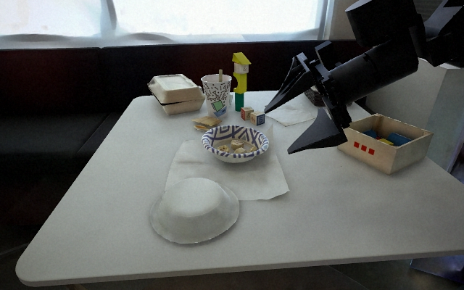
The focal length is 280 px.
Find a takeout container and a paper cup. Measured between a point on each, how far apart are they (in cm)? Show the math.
Takeout container: pixel (178, 92), depth ≈ 83.4 cm
Paper cup: pixel (217, 90), depth ≈ 77.9 cm
Gap across the image ≈ 11.8 cm
Depth gap = 83.4 − 77.9 = 5.5 cm
Total distance = √(gap across the image² + depth gap²) = √(11.8² + 5.5²) = 13.0 cm
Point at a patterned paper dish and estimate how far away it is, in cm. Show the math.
Location: (208, 141)
Opposite edges: (202, 144), (268, 144)
Apparent size = 268 − 202 = 66 px
True size ≈ 14.7 cm
Depth = focal length × true size ÷ apparent size = 280 × 14.7 ÷ 66 = 62.4 cm
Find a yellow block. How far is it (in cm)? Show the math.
Location: (241, 90)
Opposite edges: (239, 73), (239, 93)
Apparent size = 93 − 73 = 20 px
True size ≈ 5.8 cm
Depth = focal length × true size ÷ apparent size = 280 × 5.8 ÷ 20 = 81.2 cm
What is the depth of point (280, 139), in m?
0.708
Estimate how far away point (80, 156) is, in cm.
119.3
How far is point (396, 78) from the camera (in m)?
0.382
